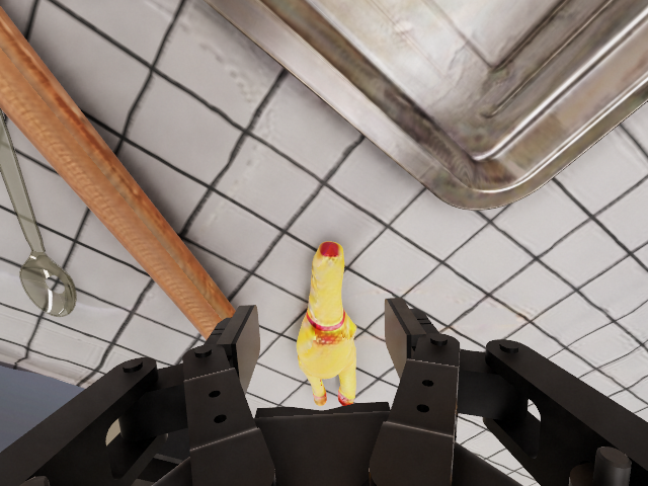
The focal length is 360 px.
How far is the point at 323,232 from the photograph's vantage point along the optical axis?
0.21 m

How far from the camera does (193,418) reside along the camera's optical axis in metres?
0.07

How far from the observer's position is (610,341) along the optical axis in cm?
27.7

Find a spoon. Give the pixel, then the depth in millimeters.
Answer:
(9, 167), 181 millimeters

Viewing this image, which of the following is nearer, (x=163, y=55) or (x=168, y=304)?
(x=163, y=55)

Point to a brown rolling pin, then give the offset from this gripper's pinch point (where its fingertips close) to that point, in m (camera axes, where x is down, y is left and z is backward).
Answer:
[116,197], offset (-0.056, 0.097, -0.020)

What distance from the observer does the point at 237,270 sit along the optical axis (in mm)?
226

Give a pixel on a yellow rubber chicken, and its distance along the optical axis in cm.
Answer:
[329,327], 22.2 cm

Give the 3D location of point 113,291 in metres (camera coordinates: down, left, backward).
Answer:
(0.031, 0.136, -0.234)

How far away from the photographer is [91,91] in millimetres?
165

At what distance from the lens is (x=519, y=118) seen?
178mm

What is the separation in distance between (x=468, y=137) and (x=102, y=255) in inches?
8.57

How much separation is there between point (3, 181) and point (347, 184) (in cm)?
18.1

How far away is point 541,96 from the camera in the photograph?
0.17 meters

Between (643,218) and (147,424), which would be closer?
(147,424)

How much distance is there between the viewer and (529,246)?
0.740 feet

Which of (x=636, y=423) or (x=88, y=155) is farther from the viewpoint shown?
(x=88, y=155)

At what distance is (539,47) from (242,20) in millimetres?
128

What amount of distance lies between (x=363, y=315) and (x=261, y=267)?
0.08m

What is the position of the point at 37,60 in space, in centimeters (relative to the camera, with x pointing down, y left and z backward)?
(-7.4, 11.7, -14.7)
